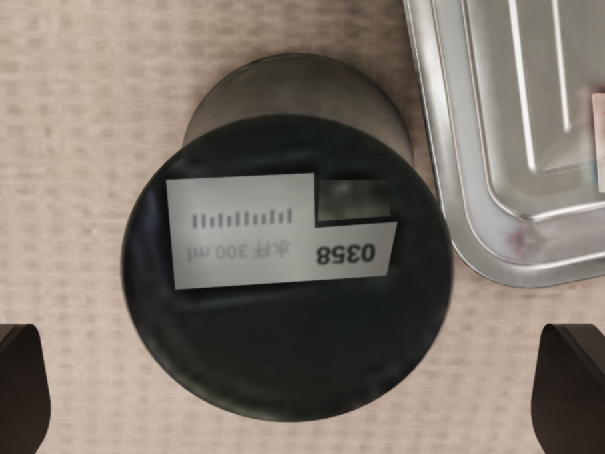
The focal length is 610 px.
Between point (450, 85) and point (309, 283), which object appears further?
point (450, 85)

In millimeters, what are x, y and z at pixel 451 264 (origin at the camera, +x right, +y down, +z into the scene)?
(35, 9, 144)

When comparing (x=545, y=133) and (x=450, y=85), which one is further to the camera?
(x=545, y=133)

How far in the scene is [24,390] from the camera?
3.84 inches

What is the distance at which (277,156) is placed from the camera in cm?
13.5

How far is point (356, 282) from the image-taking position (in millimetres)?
145

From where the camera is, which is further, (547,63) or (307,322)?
(547,63)

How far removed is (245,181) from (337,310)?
0.039 m

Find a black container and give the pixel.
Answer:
[346, 240]

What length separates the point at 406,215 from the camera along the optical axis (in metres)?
0.139

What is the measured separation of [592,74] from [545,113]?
0.021m

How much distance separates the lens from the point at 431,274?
14.4cm

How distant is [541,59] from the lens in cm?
21.8

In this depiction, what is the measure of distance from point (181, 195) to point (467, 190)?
120 millimetres

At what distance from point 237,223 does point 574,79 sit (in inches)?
5.91

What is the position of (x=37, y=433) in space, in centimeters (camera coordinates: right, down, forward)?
(-4.5, 3.5, 10.2)

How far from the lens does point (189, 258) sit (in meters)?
0.143

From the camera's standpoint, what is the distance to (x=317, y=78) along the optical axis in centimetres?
19.3
